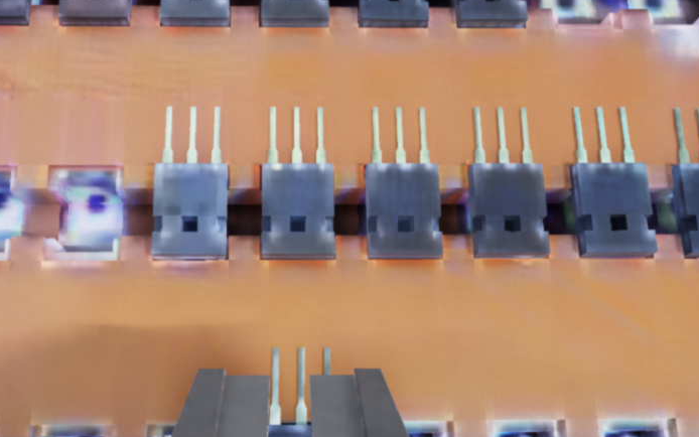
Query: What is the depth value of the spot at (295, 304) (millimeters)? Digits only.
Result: 176
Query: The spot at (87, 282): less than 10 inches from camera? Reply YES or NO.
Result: YES
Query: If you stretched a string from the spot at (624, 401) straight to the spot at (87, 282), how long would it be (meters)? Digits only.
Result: 0.117
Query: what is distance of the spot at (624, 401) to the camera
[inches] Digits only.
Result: 7.0
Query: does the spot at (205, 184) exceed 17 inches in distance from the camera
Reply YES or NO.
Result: NO
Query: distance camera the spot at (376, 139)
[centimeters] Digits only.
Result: 18.7
